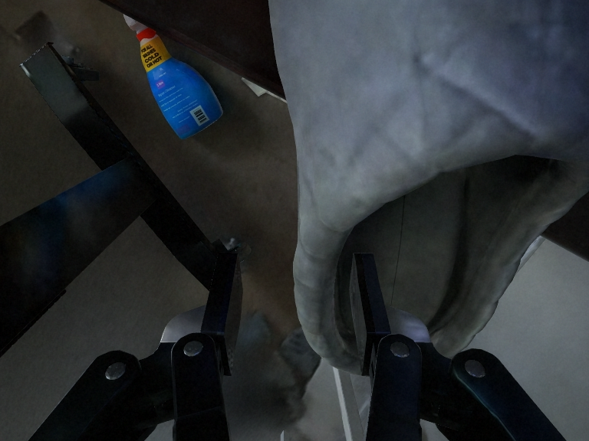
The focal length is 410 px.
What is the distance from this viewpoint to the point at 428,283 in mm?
188

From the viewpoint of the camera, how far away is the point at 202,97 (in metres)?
0.863

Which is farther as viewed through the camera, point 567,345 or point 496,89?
point 567,345

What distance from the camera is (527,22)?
0.308ft

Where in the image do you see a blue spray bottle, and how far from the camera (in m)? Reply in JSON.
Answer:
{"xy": [192, 94], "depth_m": 0.856}

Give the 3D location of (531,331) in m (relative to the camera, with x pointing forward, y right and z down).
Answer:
(0.884, 0.504, 0.238)

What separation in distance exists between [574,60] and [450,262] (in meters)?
0.104

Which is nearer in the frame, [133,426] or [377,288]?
[133,426]

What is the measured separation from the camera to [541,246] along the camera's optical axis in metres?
0.975

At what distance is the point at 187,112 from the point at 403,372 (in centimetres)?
84.5

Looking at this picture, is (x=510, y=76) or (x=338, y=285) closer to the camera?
(x=510, y=76)

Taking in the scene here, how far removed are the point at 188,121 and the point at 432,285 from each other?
0.783 meters

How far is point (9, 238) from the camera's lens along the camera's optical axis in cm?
47.6

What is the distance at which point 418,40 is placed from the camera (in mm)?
103

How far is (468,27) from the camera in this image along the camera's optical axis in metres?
0.097

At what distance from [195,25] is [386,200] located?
0.368 feet

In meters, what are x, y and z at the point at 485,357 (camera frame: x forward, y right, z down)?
(0.110, 0.051, 0.036)

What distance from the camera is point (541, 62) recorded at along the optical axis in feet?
0.313
